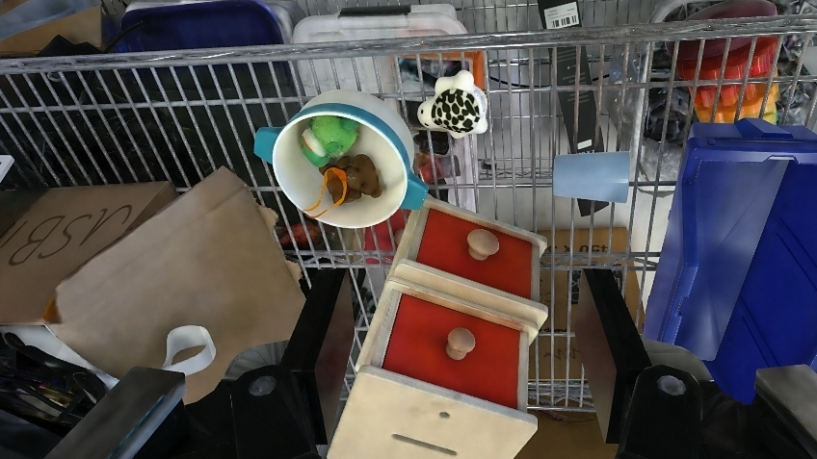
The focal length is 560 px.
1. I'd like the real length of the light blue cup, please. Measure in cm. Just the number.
6.7
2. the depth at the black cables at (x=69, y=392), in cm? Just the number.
51.0
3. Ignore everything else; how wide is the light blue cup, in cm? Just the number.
4.3
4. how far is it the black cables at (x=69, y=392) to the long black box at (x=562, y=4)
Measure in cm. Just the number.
83.2
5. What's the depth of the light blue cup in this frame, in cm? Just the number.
50.4
